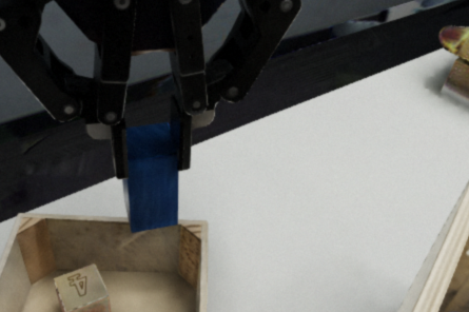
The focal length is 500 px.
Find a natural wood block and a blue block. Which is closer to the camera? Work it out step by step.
Natural wood block: at (88, 299), depth ≈ 32.6 cm
Blue block: at (150, 186), depth ≈ 27.3 cm
Comparison: 27.3 < 32.6
Answer: blue block
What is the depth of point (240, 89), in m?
0.24
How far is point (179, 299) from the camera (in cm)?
36.2
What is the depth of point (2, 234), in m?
0.40
